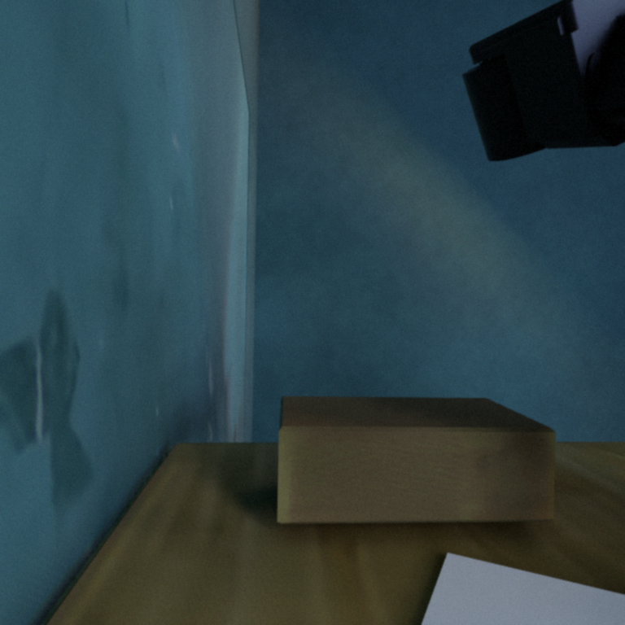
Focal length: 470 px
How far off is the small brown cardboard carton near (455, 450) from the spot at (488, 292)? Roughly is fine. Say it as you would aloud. six feet
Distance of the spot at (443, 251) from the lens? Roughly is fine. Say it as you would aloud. six feet
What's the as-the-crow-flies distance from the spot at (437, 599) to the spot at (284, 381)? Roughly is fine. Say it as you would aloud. six feet
